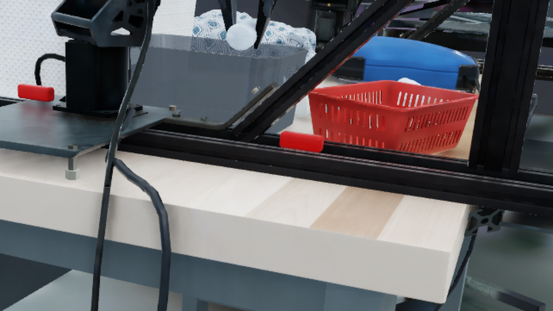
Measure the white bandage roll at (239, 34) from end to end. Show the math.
Real span ≈ 3.1 cm
Endpoints: (226, 34), (256, 34)
Apparent span = 256 − 226 = 30 px
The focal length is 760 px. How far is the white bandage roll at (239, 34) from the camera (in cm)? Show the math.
Depth = focal length × real span / apparent span = 760 × 3.1 / 30 = 78.5 cm
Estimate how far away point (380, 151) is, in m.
0.664
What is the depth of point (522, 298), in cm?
232.5
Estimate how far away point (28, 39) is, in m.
0.842
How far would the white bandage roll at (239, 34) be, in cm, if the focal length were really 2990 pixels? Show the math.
Depth = focal length × real span / apparent span = 2990 × 3.1 / 30 = 309.0 cm
